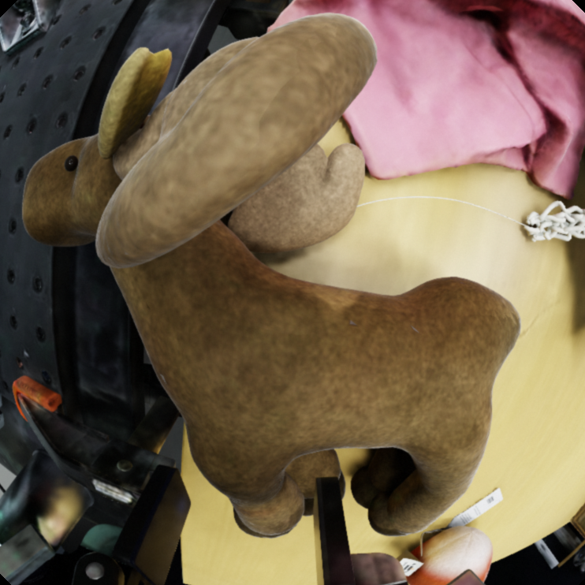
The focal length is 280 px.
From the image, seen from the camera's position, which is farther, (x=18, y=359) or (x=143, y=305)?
(x=18, y=359)

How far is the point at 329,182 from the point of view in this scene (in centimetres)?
8.8

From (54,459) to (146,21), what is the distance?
22.0cm

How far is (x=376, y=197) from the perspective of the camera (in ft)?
0.348

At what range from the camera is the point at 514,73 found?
0.225 feet

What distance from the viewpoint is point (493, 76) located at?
0.241 ft

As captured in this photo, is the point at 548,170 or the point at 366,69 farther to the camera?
the point at 548,170

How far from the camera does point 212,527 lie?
14.4cm

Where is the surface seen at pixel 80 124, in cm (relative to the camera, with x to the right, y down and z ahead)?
(-9.4, -7.5, 8.3)

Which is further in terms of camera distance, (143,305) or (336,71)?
(143,305)

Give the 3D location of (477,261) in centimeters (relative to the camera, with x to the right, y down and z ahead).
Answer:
(8.8, -1.5, 11.2)

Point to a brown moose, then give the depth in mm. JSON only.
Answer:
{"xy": [298, 357], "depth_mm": 54}

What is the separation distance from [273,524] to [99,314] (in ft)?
0.390

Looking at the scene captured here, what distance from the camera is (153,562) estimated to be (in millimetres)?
42

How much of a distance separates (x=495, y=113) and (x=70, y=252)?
0.204 m

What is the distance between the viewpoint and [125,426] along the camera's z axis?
12.2 cm

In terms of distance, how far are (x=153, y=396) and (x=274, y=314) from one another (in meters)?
0.142

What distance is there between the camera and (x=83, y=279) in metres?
0.107
